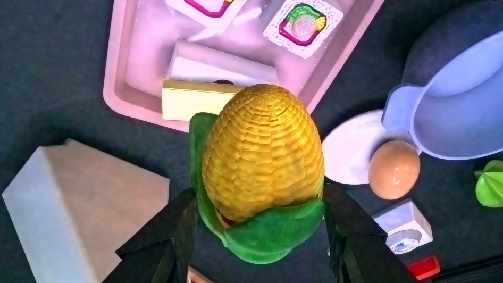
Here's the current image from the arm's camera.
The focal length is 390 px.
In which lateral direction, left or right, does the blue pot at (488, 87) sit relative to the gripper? Right, I think.
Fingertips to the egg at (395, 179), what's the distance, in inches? Around 8.6 in, I'd say.
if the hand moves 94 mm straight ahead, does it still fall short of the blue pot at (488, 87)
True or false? True
